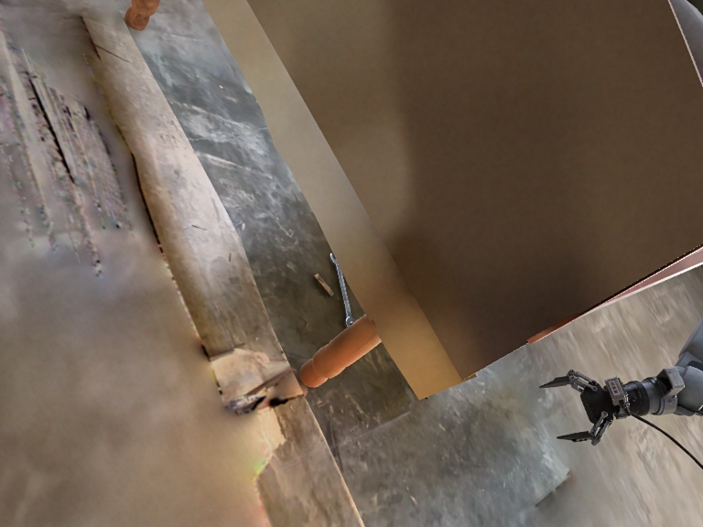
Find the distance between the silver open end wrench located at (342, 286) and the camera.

Approximately 1.393 m.

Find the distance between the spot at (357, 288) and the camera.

Approximately 1.066 m.

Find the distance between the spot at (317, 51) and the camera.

Approximately 1.056 m.

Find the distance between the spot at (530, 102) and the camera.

Approximately 0.825 m.

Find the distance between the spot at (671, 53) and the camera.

Approximately 0.710 m.

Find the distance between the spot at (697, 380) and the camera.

Approximately 1.213 m.

